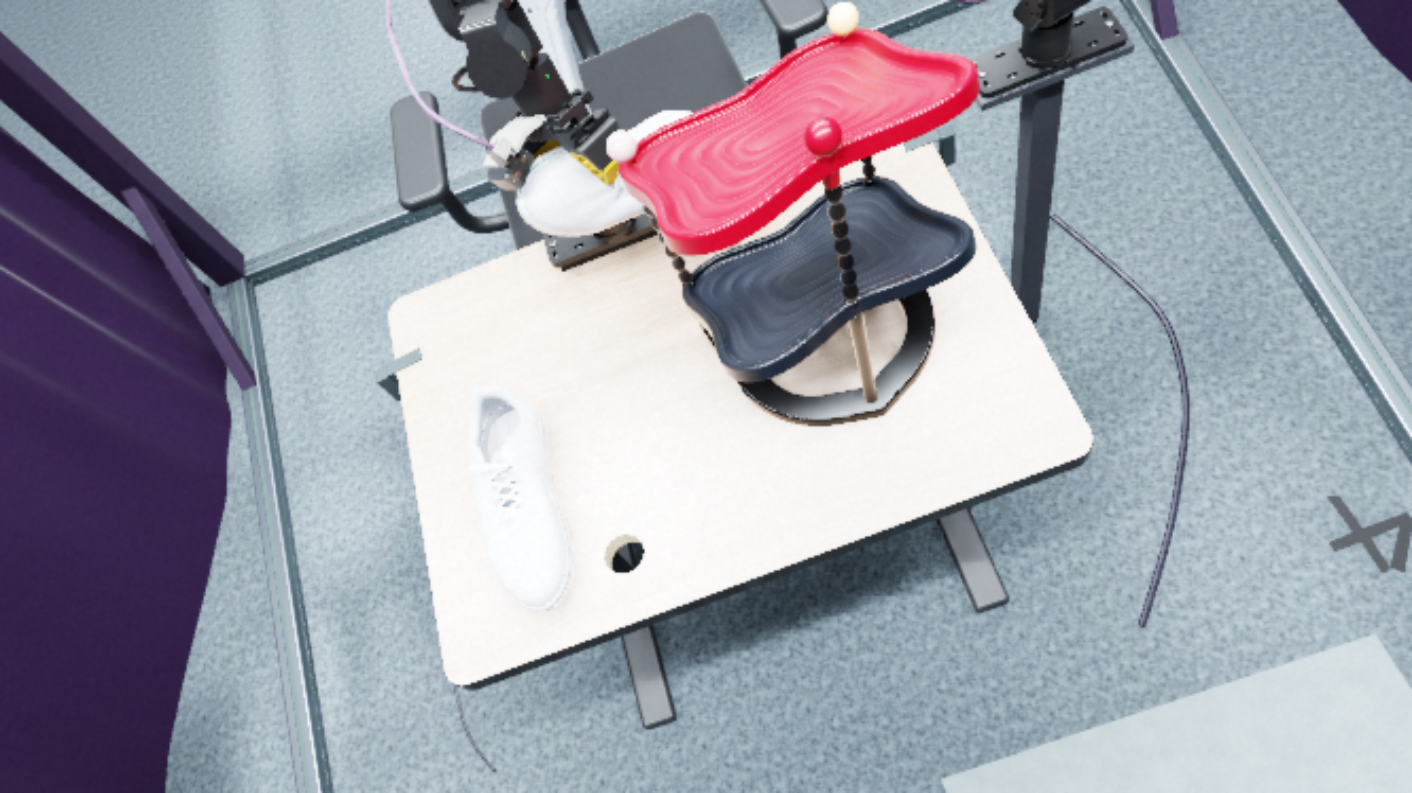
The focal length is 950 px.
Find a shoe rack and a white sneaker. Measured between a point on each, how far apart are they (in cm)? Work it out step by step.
Shoe rack: at (796, 272), depth ≈ 106.4 cm
White sneaker: at (533, 575), depth ≈ 107.7 cm
Gap in the image plane ≈ 45.1 cm
Depth gap = 107.7 - 106.4 = 1.3 cm
Straight-line distance = √(gap in the image plane² + depth gap²) = √(45.1² + 1.3²) = 45.1 cm
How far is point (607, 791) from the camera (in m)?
1.629
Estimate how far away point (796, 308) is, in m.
1.002
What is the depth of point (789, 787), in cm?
156.6
